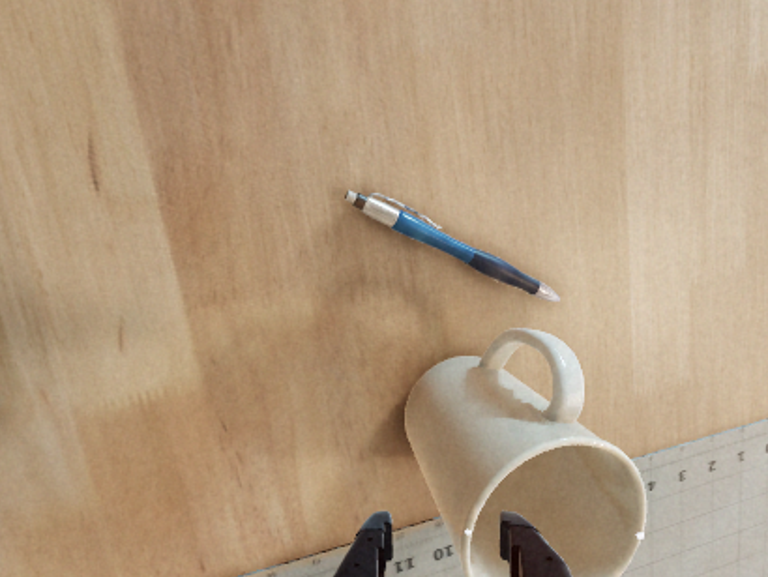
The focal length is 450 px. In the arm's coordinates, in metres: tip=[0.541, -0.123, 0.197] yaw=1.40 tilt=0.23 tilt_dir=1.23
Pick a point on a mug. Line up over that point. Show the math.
Mug: pixel (497, 452)
Where the gripper would land: (362, 370)
Error right in the image ~ 0.035 m
Error up in the image ~ 0.003 m
Image right, in the arm's axes = (cos(yaw), sin(yaw)) = (cos(1.40), sin(1.40)) = (0.170, 0.985)
Image up, in the arm's axes = (-sin(yaw), cos(yaw)) = (-0.985, 0.170)
Move = error right * image right + error up * image up = 0.035 * (0.170, 0.985) + 0.003 * (-0.985, 0.170) = (0.003, 0.035) m
New position = tip + move = (0.541, -0.123) + (0.003, 0.035) = (0.544, -0.088) m
Length of the move = sqrt(0.003**2 + 0.035**2) = 0.035 m
Lined up to begin with (within 0.02 m)? 0.035 >= 0.02, so no
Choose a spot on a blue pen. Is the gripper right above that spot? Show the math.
Blue pen: pixel (394, 214)
Where the gripper would land: (362, 370)
Error right in the image ~ 0.015 m
Error up in the image ~ 0.088 m
Image right, in the arm's axes = (cos(yaw), sin(yaw)) = (cos(1.40), sin(1.40)) = (0.170, 0.985)
Image up, in the arm's axes = (-sin(yaw), cos(yaw)) = (-0.985, 0.170)
Move = error right * image right + error up * image up = 0.015 * (0.170, 0.985) + 0.088 * (-0.985, 0.170) = (-0.084, 0.030) m
New position = tip + move = (0.541, -0.123) + (-0.084, 0.030) = (0.457, -0.093) m
Length of the move = sqrt((-0.084)**2 + 0.030**2) = 0.089 m
Lined up (within 0.02 m)? 0.089 >= 0.02, so no
